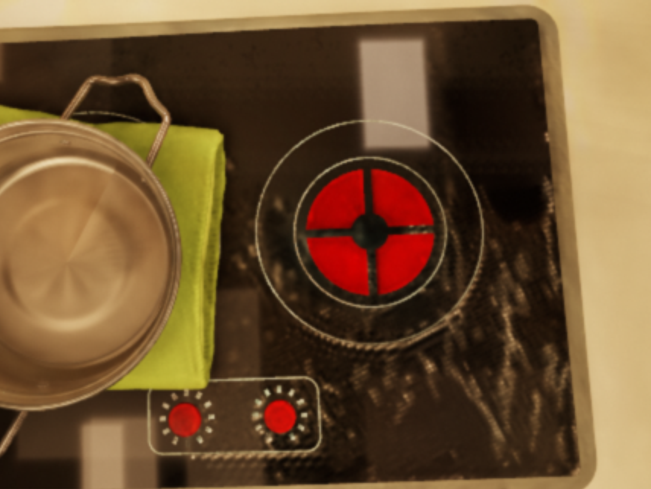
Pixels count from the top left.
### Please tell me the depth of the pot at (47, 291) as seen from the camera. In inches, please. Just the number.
9.2

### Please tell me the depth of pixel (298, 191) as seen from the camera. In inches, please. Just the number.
9.9

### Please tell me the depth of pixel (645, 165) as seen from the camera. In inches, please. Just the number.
10.2

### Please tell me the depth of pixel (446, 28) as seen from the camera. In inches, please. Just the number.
10.1

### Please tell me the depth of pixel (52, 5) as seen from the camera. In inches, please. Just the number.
10.1

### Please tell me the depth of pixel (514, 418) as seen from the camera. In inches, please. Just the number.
9.9

